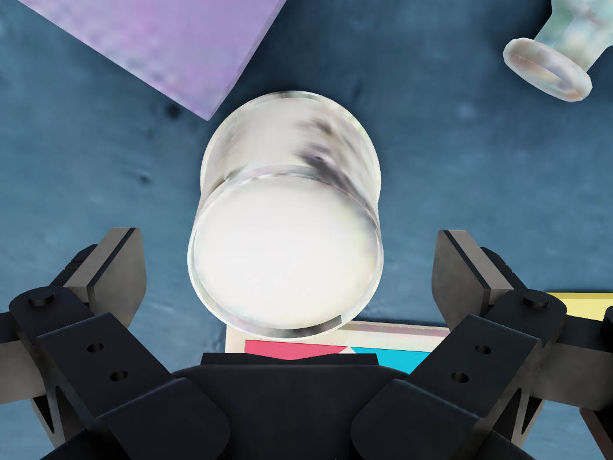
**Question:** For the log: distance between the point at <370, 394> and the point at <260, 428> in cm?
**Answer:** Around 1.8 cm

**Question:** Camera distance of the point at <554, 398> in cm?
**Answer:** Around 10.6 cm

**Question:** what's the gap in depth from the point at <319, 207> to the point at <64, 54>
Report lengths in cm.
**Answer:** Around 5.0 cm

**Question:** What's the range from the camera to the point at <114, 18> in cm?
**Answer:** Around 13.4 cm

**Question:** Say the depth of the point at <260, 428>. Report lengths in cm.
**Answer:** Around 7.4 cm

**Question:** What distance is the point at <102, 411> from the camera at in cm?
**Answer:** Around 6.7 cm

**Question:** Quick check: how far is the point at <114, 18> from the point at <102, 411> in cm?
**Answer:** Around 10.7 cm

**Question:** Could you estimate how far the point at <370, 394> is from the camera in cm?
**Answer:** Around 8.1 cm

